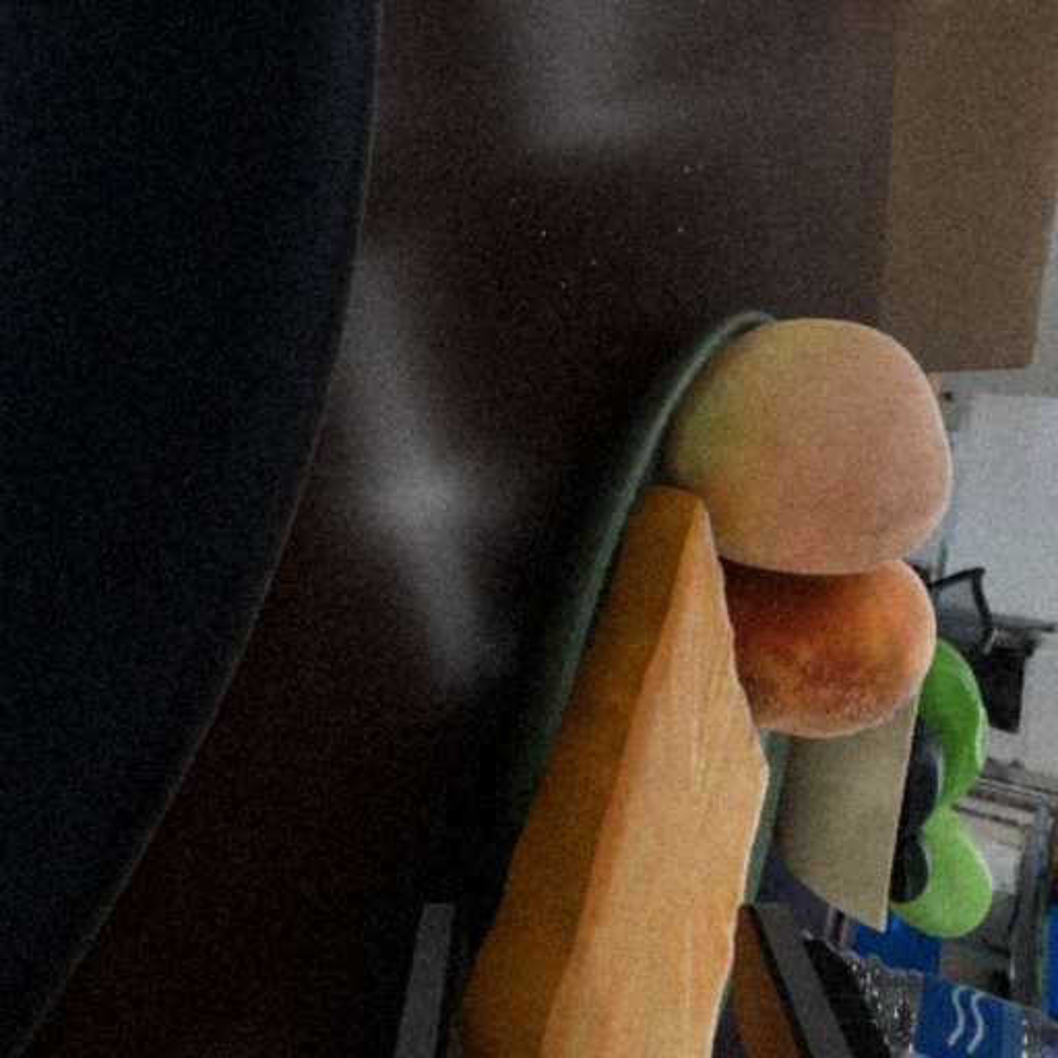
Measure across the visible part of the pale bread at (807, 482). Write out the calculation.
Real size ≈ 6.3 cm
Edge pixels: (807, 318), (807, 573)
Apparent size = 573 - 318 = 255 px
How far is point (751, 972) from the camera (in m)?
0.129
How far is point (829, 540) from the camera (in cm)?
19.3
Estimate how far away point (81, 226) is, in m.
0.070
